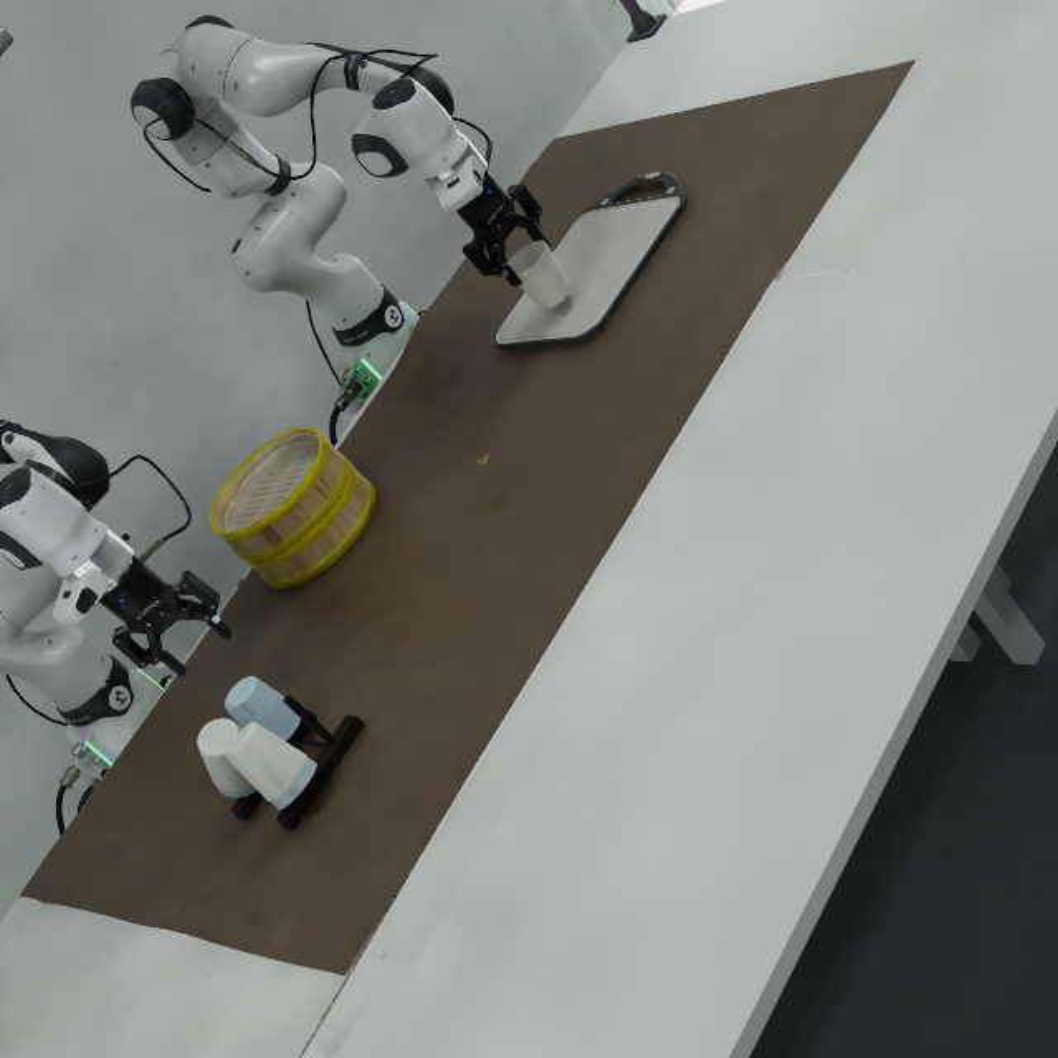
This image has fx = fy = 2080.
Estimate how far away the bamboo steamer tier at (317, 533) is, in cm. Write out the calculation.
Real span ≈ 21.8 cm
Endpoints: (267, 583), (370, 482)
Span in the image = √((370 − 267)² + (583 − 482)²) = 144 px
Distance = focal length × real span / span in the image = 2080 × 21.8 / 144 = 314.9 cm
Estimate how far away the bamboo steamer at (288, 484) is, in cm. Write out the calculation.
Real span ≈ 21.7 cm
Endpoints: (228, 545), (330, 443)
Span in the image = √((330 − 228)² + (545 − 443)²) = 144 px
Distance = focal length × real span / span in the image = 2080 × 21.7 / 144 = 313.4 cm
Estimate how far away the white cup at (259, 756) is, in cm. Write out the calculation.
Real span ≈ 9.4 cm
Endpoints: (234, 738), (292, 781)
Span in the image = √((292 − 234)² + (781 − 738)²) = 72 px
Distance = focal length × real span / span in the image = 2080 × 9.4 / 72 = 271.6 cm
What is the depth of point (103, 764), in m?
3.29
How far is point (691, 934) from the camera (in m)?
2.10
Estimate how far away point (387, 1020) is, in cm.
229.8
